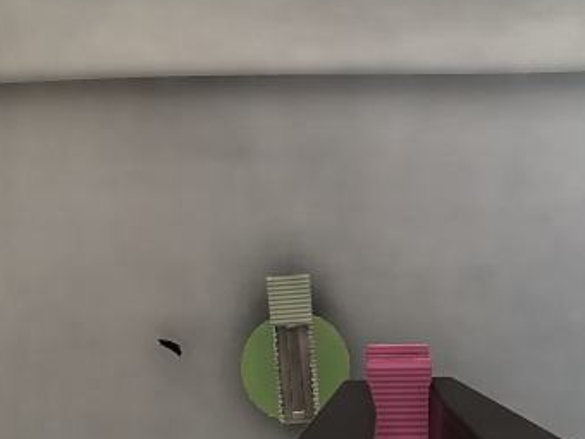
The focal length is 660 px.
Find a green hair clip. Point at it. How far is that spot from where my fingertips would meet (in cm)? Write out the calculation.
Where the fingertips would meet: at (389, 410), depth ≈ 10.7 cm
Green hair clip: at (286, 374), depth ≈ 15.1 cm
Forward = object depth - fingertip depth = 15.1 - 10.7 = 4.4 cm
Right of the fingertips ≈ -2.1 cm
Down from the fingertips ≈ 0.3 cm
Straight-line distance = √(forward² + right² + down²) = √(4.4² + (-2.1)² + 0.3²) = 4.9 cm
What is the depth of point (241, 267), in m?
0.162
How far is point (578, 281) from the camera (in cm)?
16.0
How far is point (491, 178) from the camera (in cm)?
16.3
